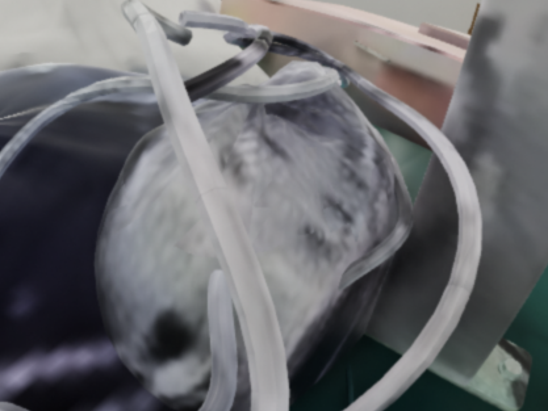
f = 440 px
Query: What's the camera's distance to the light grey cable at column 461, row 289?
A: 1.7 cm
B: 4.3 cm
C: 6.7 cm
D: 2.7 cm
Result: C: 6.7 cm
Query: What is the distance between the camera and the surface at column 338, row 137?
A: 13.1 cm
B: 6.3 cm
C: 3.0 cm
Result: A: 13.1 cm
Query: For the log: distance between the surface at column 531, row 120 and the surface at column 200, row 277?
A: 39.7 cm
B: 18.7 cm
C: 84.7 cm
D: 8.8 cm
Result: D: 8.8 cm
